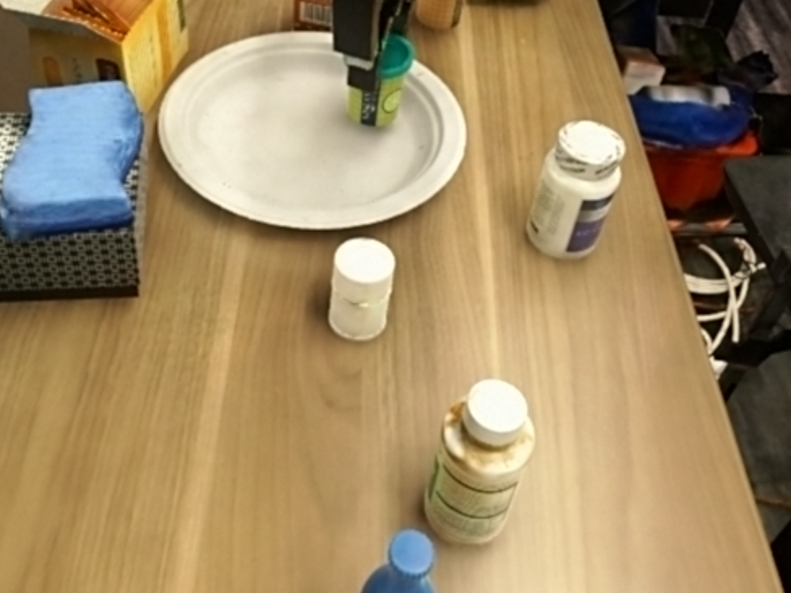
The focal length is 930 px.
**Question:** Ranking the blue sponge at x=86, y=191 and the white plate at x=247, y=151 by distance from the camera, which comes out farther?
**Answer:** The white plate.

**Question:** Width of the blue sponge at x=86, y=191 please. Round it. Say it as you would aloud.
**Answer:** Eight centimetres.

